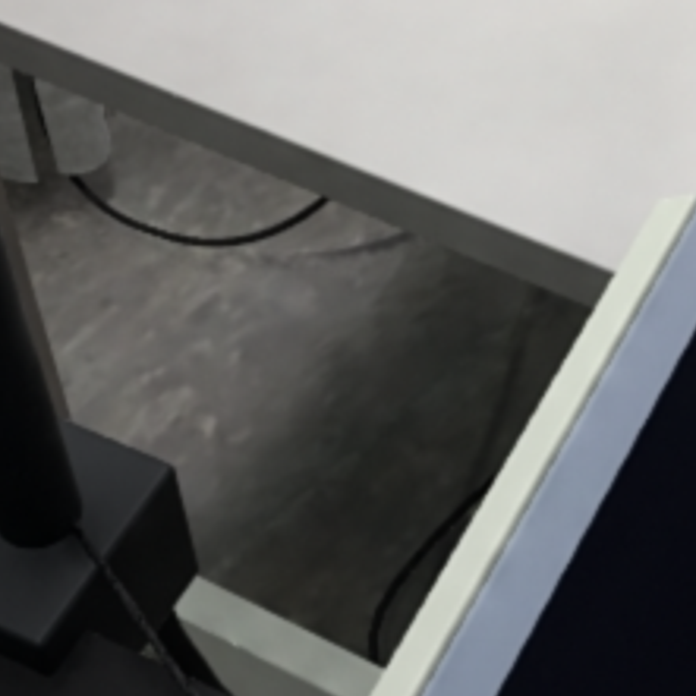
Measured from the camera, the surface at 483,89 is 0.87 m away.
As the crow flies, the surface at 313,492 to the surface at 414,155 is 0.83 m.
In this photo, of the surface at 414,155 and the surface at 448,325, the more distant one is the surface at 448,325.
